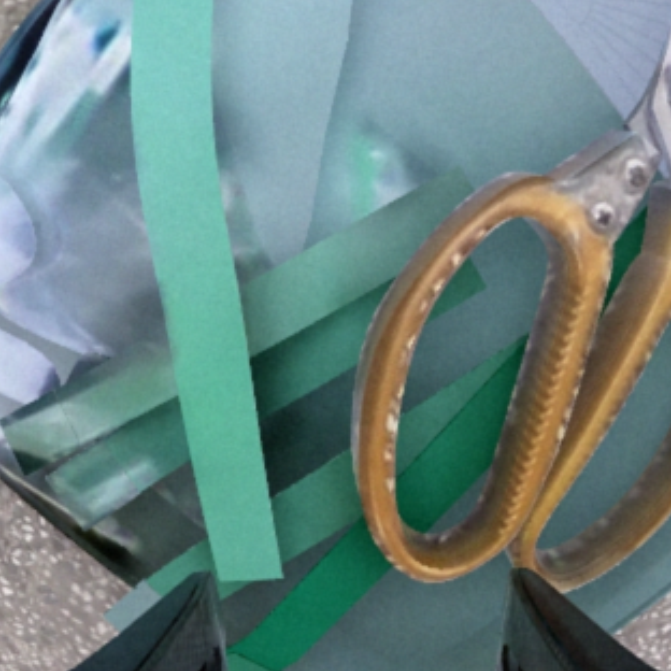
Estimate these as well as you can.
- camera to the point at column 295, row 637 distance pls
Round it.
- around 6 in
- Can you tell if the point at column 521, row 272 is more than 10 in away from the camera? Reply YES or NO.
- NO
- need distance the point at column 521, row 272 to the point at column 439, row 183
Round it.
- around 1 in
